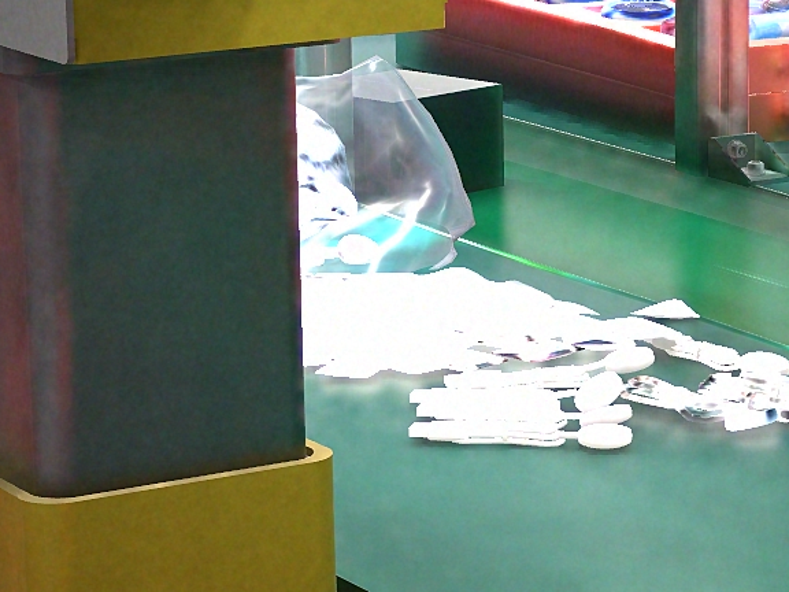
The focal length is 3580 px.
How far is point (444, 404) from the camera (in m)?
1.883
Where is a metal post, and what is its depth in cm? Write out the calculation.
Position in the image: (721, 34)
Edges: (675, 88), (748, 88)
Span in pixels = 748 - 675 = 73 px
Actual span: about 5.4 cm
Depth = focal length * actual span / span in pixels = 3580 * 5.4 / 73 = 264.8 cm
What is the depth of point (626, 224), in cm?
246.4
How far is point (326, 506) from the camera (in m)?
1.520
